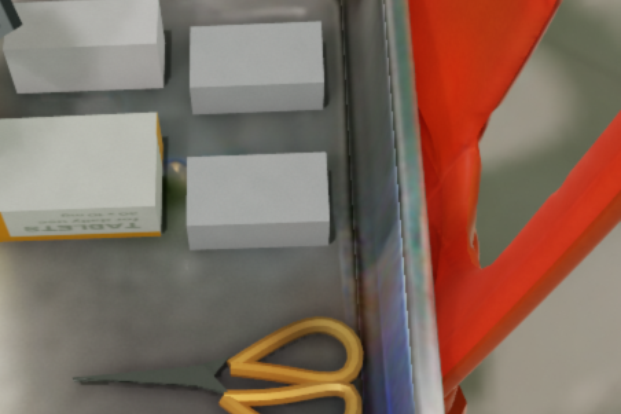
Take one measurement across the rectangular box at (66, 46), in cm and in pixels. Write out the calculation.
True size: about 9.7 cm
Edge pixels: (2, 49), (164, 42)
Size in the image = sqrt((164 - 2)^2 + (49 - 42)^2) = 162 px
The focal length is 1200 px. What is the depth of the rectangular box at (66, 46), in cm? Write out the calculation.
Distance from the camera = focal length * true size / size in the image = 1200 * 9.7 / 162 = 71.9 cm
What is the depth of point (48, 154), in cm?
69.0
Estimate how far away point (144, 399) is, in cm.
65.2
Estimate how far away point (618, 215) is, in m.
0.50
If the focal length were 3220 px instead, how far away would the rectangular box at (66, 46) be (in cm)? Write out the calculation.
Distance from the camera = focal length * true size / size in the image = 3220 * 9.7 / 162 = 192.8 cm
